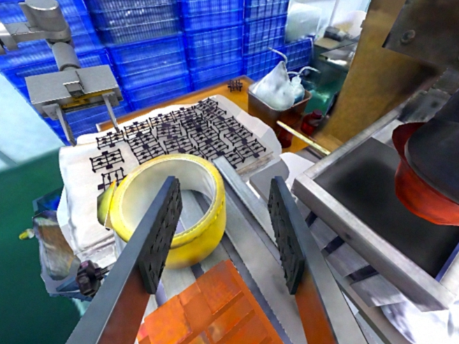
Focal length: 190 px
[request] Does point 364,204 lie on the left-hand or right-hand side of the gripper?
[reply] Right, that's it.
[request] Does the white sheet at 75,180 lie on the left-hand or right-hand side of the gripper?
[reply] Left, that's it.
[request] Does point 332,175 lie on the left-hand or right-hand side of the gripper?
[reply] Right, that's it.
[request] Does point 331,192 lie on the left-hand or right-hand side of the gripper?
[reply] Right, that's it.
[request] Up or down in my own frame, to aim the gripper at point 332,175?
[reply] Shift down.
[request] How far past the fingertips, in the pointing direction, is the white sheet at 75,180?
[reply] Roughly 243 mm.
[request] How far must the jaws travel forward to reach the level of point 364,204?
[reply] Roughly 31 mm ahead of the tips.
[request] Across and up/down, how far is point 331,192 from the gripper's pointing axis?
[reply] Move 92 mm right and 33 mm down.
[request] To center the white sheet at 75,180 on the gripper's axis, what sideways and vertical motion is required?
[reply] Go 320 mm left and 157 mm down.
